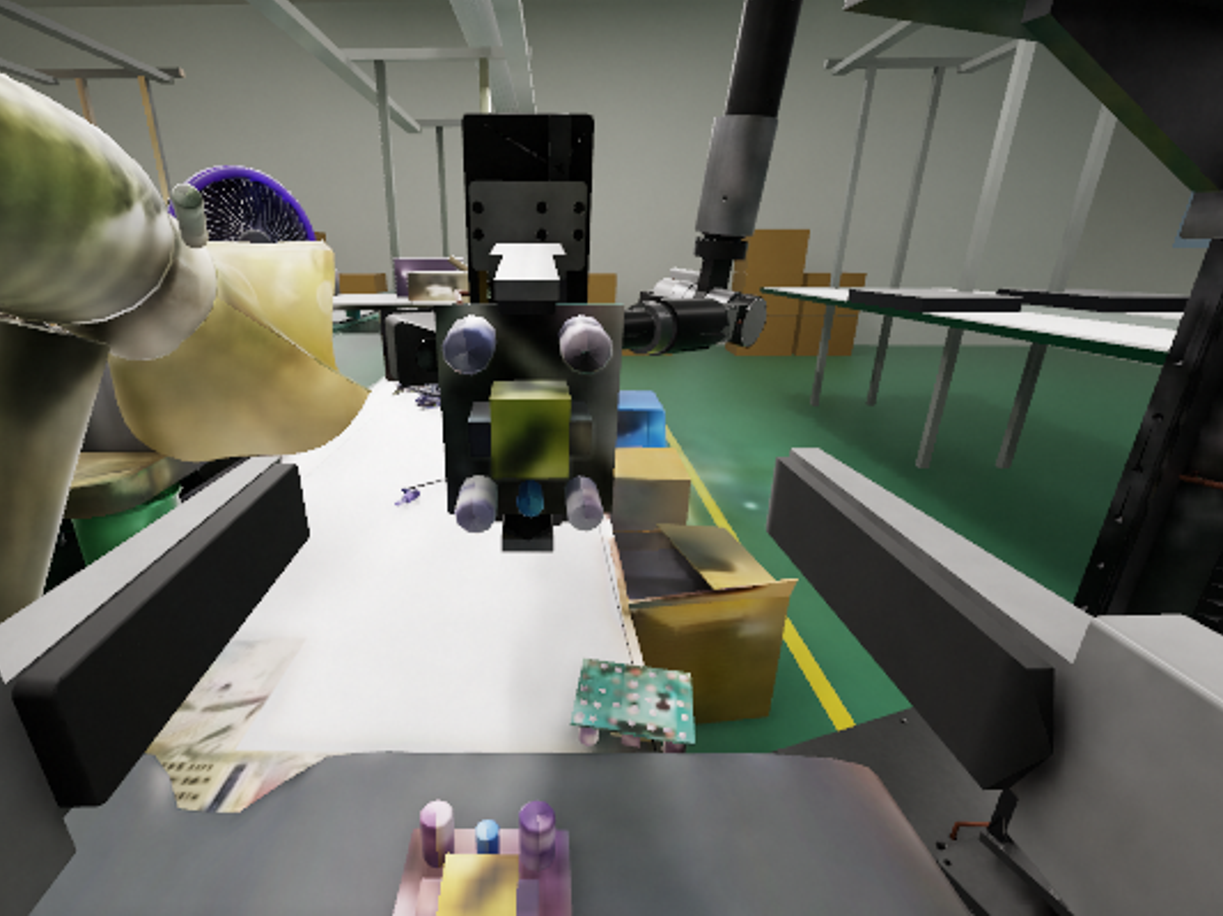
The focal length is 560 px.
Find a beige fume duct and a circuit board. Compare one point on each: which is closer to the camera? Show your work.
Beige fume duct: at (125, 281), depth ≈ 21.4 cm
Circuit board: at (611, 701), depth ≈ 25.3 cm
Depths: 21.4 < 25.3
Answer: beige fume duct
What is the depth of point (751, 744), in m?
1.172
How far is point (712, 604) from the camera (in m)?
1.119
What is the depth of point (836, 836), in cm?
15.2
